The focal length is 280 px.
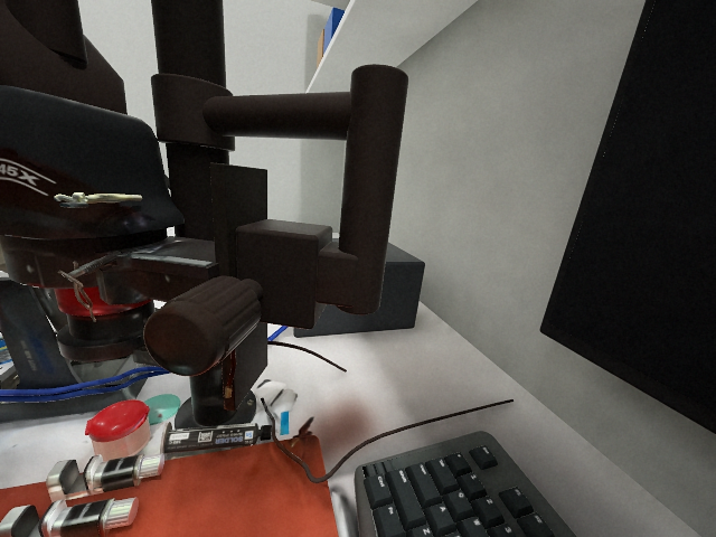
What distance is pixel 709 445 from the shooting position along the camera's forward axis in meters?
0.228

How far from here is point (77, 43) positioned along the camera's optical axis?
163 mm

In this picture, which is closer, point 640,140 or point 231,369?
point 231,369

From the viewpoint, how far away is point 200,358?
119 millimetres

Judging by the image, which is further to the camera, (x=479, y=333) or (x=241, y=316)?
(x=479, y=333)

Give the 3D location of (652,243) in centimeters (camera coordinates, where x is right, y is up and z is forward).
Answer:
(22.3, 1.9, 21.1)

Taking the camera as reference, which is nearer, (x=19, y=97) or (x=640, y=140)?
(x=19, y=97)

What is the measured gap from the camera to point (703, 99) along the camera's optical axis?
0.186m

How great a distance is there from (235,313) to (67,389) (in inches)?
11.01

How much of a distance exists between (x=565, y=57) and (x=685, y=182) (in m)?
0.243

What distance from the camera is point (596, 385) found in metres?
0.306

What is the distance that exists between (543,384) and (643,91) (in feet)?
1.070

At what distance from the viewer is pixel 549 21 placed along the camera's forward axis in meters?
0.356

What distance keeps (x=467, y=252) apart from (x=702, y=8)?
350 mm

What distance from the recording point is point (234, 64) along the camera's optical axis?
1.083 m

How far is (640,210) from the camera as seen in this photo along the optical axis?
0.714 feet

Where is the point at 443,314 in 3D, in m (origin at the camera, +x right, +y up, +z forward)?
(0.175, -0.095, 0.571)
